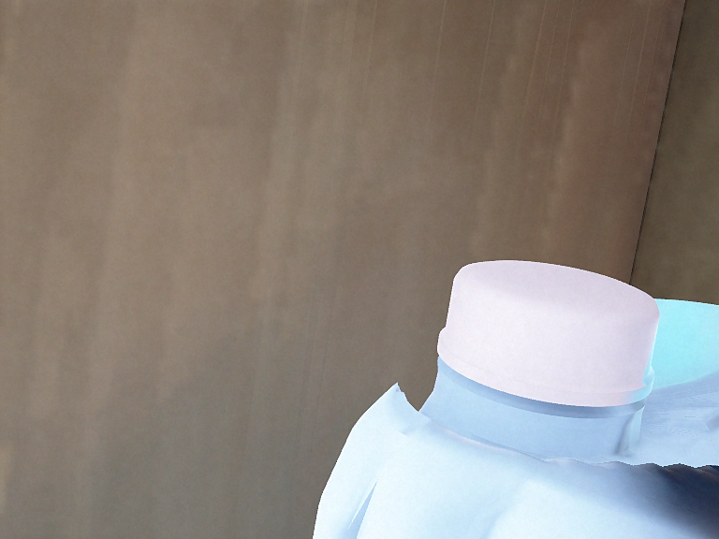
- In this picture, how far from the camera is the spot at pixel [667, 29]?
- Maybe 379 mm.
- What's the extra depth of the spot at pixel [623, 6] beyond the spot at pixel [89, 244]?
- 165 mm.
- distance camera the spot at pixel [715, 507]
- I'd say 119 mm.
- Work out how far the spot at pixel [176, 182] is from the camera's viewpoint.
- Depth: 187 mm.
- What's the depth of the spot at pixel [68, 494] in this frame?
- I'd say 185 mm.
